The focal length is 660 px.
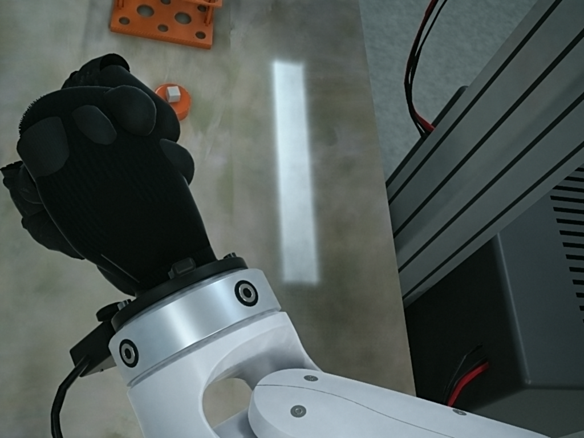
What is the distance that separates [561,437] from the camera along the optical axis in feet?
4.601

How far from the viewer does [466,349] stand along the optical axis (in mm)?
796

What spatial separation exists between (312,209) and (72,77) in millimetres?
271

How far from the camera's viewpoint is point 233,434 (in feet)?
0.899

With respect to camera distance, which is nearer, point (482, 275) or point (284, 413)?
point (284, 413)

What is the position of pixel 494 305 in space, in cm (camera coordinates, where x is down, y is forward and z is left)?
(9.8, 74.8, -22.9)

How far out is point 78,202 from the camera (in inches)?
11.60

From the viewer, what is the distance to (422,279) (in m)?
0.819

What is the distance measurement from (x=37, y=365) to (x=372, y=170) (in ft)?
1.133

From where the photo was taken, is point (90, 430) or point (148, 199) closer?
point (148, 199)

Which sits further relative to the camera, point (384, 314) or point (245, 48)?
point (245, 48)

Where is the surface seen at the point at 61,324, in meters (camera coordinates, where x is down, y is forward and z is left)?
(0.078, 0.492, 0.171)

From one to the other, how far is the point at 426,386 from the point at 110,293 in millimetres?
517

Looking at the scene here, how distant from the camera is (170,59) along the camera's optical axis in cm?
63.6

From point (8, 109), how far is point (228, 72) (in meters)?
0.204

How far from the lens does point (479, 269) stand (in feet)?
2.570

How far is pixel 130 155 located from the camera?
312 mm
